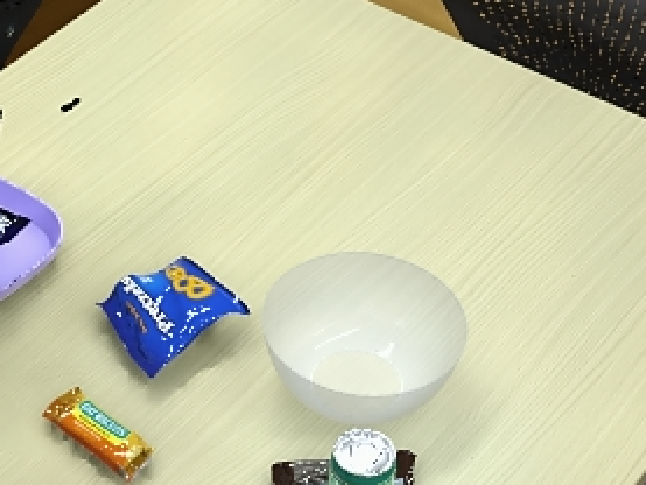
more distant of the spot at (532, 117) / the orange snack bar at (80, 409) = the spot at (532, 117)
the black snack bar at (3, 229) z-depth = 1.74 metres
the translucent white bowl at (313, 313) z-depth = 1.78 metres
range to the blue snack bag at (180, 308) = 1.74 metres
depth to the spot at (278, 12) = 2.22 metres
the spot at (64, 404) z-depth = 1.67 metres
